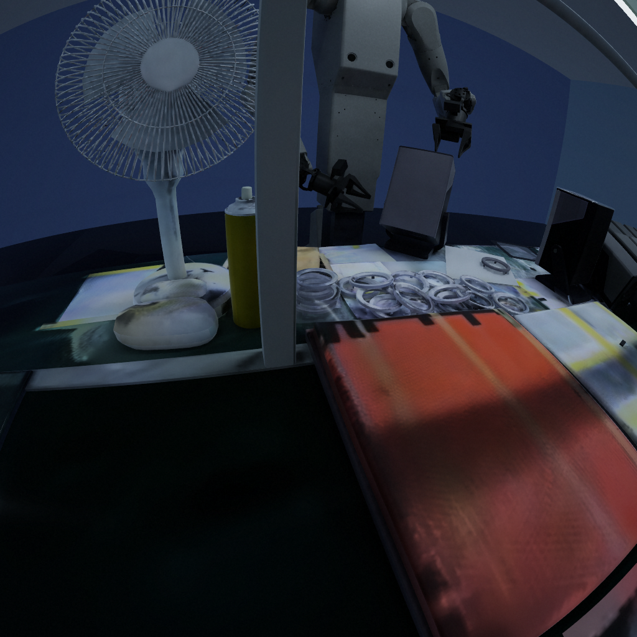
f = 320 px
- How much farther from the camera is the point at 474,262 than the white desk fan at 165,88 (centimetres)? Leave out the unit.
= 54.5
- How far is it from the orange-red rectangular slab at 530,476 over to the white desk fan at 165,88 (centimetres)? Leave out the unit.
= 55.2
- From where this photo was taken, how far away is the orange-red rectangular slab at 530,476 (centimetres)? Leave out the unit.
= 24.7
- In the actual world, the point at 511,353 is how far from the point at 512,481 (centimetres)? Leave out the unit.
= 22.5
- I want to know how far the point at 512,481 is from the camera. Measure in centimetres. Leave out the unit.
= 24.5
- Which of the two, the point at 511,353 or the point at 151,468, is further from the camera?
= point at 511,353
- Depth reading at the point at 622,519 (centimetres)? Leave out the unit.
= 18.3
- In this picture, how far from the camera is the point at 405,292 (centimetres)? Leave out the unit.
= 60.1
